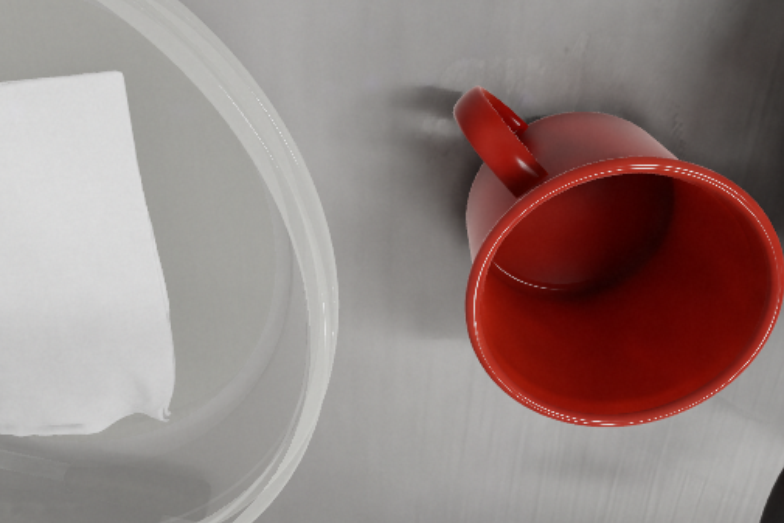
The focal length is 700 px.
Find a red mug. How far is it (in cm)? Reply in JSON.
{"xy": [586, 287], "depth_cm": 29.3}
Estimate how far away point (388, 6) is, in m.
0.255
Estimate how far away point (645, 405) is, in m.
0.227
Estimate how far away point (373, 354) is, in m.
0.321
